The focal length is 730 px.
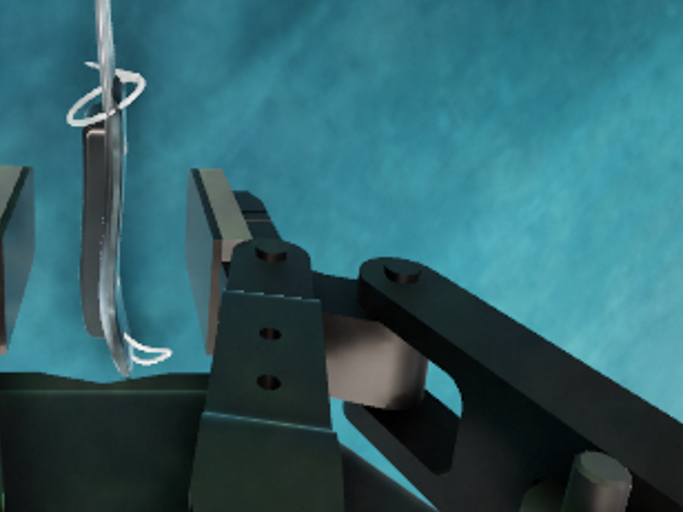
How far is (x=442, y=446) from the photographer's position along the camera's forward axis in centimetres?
11.5

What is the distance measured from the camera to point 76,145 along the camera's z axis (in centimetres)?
18.4

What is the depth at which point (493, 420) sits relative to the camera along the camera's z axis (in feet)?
0.326

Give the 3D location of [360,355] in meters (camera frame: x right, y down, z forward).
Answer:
(0.001, 0.014, 0.116)

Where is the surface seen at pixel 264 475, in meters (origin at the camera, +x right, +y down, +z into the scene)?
(-0.007, 0.017, 0.064)

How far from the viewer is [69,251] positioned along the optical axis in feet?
0.645

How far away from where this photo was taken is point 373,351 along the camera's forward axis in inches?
4.55

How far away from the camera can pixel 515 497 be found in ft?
0.326

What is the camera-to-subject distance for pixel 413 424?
11.9 cm

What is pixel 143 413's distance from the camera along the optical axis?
0.264ft

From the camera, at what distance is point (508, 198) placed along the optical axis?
28.2 cm

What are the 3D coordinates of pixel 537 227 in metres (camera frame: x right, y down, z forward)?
(0.066, -0.014, 0.297)
